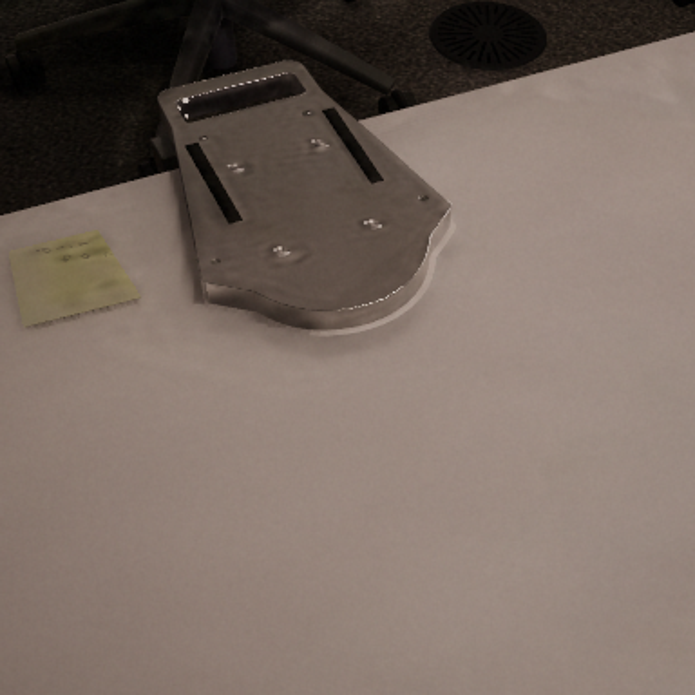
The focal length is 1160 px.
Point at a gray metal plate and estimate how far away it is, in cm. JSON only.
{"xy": [268, 241], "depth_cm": 82.1}
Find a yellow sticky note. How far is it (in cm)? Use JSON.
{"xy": [53, 286], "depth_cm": 80.7}
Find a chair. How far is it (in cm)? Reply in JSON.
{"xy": [203, 31], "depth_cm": 184.2}
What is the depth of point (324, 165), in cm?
87.7
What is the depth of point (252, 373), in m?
0.77
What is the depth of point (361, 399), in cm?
75.9
